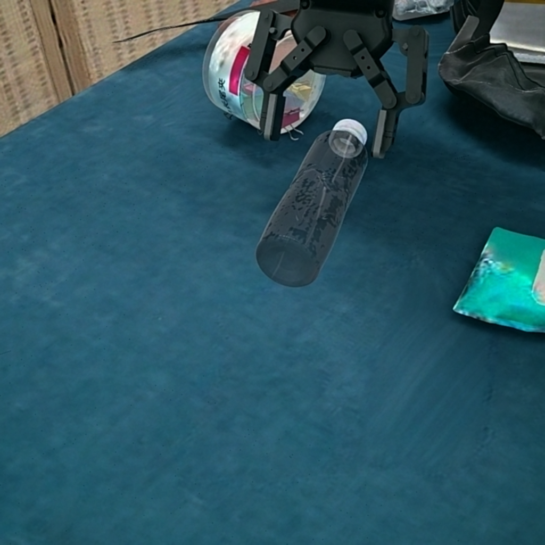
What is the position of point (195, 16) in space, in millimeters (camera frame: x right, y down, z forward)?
(-130, -430, 1474)

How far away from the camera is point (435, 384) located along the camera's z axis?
61.7cm

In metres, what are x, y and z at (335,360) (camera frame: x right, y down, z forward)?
(0.045, 0.064, 0.640)

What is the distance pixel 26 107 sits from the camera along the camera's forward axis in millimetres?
1442

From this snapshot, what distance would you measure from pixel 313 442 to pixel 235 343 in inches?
4.26

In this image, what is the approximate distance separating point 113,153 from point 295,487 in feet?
1.381

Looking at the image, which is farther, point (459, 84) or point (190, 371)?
point (459, 84)

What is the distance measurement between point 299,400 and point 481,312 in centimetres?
15.1

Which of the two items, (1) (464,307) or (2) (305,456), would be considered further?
(1) (464,307)

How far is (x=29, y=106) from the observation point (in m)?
1.444

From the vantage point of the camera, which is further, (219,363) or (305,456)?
(219,363)

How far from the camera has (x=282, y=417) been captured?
1.987 ft

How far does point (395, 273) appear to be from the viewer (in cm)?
70.1

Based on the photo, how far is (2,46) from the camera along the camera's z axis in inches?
53.56

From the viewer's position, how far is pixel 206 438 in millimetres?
597

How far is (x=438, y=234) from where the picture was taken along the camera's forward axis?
2.398 feet

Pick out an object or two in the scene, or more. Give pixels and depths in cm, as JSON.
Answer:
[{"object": "clear plastic bottle", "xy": [339, 167], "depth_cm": 72.6}]

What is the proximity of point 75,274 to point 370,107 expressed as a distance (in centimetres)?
34.3
